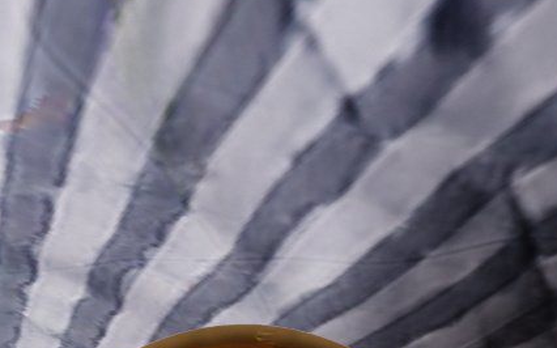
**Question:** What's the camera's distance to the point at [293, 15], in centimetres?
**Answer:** Close to 8.5cm.

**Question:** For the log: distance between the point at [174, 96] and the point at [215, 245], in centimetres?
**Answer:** I get 4.7cm.

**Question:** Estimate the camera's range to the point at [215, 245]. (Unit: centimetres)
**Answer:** The point at [215, 245] sits about 13.9cm away.

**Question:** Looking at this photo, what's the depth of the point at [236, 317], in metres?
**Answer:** 0.169m, roughly.

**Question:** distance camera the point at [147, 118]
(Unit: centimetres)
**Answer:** Around 10.3cm.

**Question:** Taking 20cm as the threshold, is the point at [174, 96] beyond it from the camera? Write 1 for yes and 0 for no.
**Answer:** 0

